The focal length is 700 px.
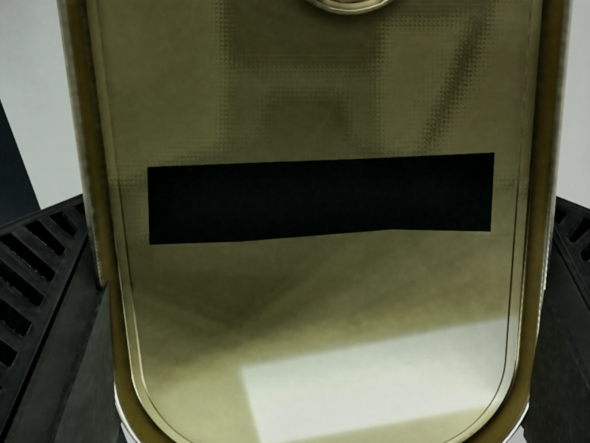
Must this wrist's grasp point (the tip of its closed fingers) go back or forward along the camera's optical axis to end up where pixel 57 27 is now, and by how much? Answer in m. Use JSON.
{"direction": "forward", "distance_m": 0.112}

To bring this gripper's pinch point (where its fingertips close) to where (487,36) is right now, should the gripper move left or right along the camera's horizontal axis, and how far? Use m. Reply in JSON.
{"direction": "right", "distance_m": 0.018}

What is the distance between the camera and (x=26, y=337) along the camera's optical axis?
79 millimetres

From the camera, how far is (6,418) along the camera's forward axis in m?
0.069

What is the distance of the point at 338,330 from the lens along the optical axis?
9.2cm

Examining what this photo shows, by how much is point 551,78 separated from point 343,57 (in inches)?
0.93

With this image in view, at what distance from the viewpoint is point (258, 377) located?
9.4 cm

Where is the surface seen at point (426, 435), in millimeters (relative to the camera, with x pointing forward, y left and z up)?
(97, -18, -29)

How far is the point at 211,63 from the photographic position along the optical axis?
3.18 inches

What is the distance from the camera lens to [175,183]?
8.5cm

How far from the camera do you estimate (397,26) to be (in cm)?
7.9

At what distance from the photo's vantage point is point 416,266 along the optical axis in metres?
0.089

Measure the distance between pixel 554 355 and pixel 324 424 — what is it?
0.032 metres

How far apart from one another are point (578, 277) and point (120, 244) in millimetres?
58

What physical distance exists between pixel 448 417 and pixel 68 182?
0.589 feet

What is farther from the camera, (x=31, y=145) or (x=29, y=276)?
(x=31, y=145)

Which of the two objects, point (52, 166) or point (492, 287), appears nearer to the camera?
point (492, 287)

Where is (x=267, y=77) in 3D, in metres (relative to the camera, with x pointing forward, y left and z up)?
(0.081, 0.003, 0.017)

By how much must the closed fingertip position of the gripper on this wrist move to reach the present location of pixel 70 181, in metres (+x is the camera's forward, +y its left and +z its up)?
(0.129, 0.080, 0.018)

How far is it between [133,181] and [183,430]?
0.117 feet

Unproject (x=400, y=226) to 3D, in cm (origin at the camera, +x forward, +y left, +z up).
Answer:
(8.7, -1.3, -0.1)

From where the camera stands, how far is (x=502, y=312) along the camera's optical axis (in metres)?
0.091

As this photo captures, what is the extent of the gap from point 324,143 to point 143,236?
1.00 inches

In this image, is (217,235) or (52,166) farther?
(52,166)

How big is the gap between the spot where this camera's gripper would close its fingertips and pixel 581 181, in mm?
161
